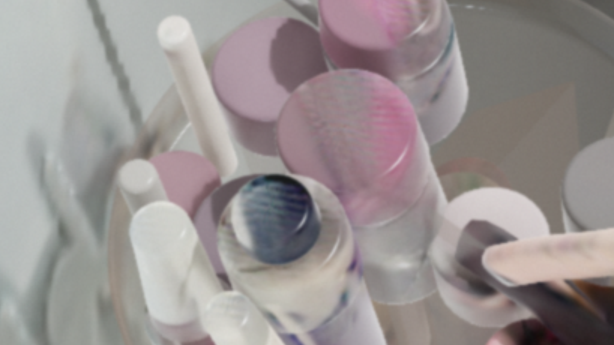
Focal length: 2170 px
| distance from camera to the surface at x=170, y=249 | 70.7 centimetres |
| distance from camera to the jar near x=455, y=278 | 77.6 centimetres |
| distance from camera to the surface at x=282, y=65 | 83.1 centimetres |
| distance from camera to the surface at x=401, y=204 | 75.4 centimetres |
